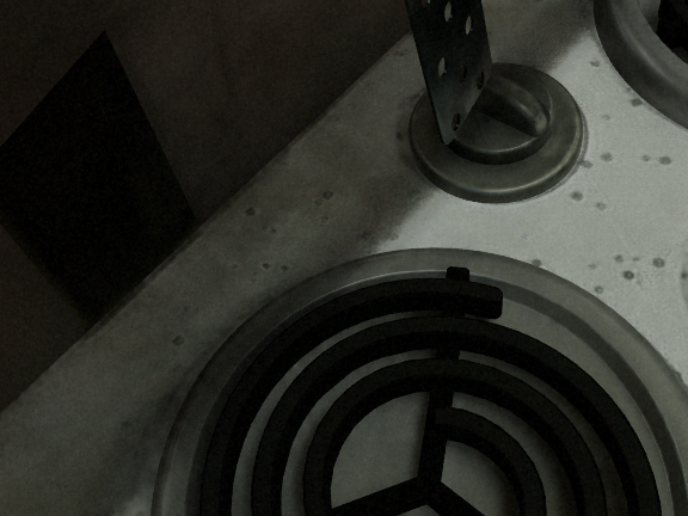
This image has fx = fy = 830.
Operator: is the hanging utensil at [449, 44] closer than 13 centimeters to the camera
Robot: no
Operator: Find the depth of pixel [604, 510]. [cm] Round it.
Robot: around 17 centimeters
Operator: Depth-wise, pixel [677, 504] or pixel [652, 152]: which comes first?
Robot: pixel [677, 504]
